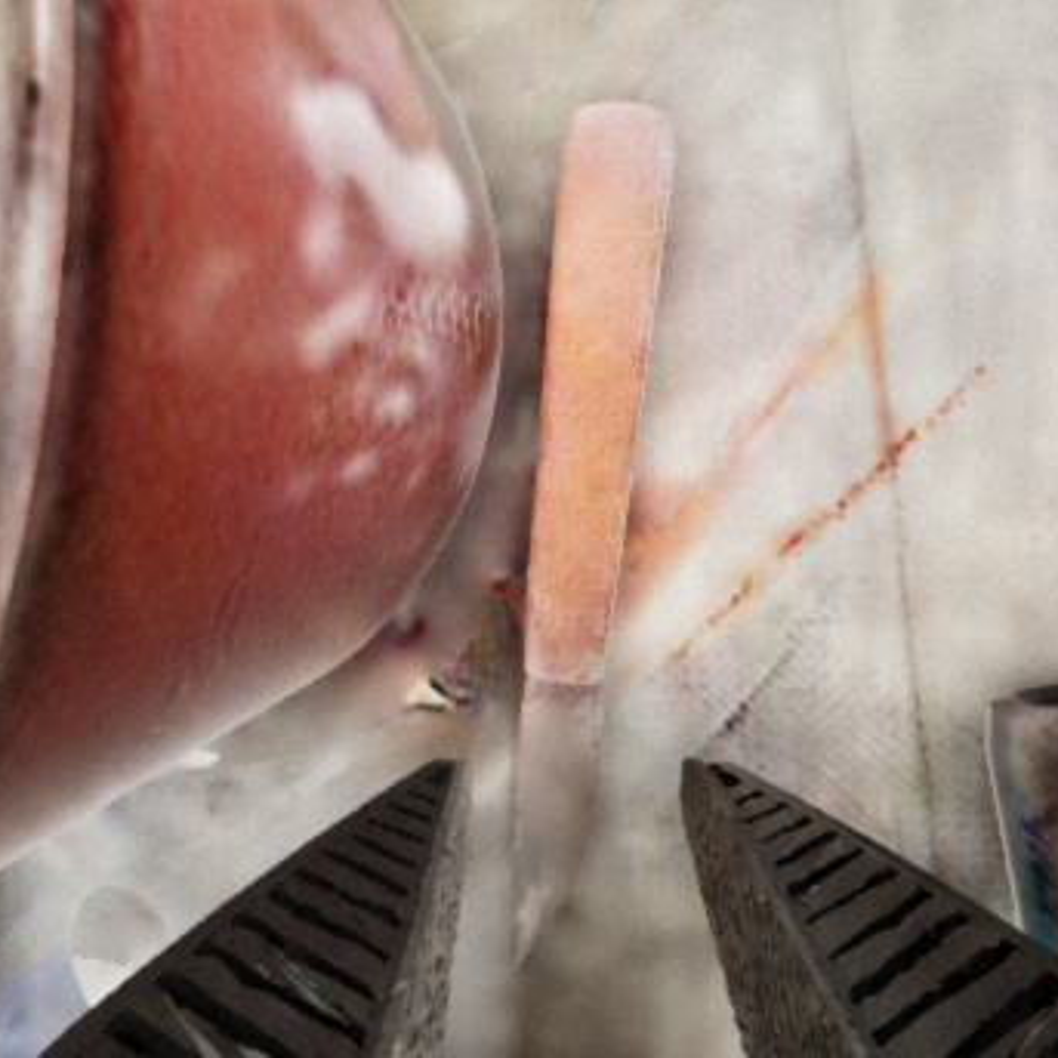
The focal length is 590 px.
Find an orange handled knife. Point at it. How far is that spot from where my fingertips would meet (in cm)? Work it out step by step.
Where the fingertips would meet: at (576, 774), depth ≈ 8.6 cm
Orange handled knife: at (572, 473), depth ≈ 11.0 cm
Forward = object depth - fingertip depth = 11.0 - 8.6 = 2.4 cm
Right of the fingertips ≈ 0.1 cm
Down from the fingertips ≈ -4.5 cm
Straight-line distance = sqrt(forward^2 + right^2 + down^2) = sqrt(2.4^2 + 0.1^2 + (-4.5)^2) = 5.1 cm
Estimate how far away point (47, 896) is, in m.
0.18
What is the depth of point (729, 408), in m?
0.11
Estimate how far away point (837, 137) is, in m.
0.10
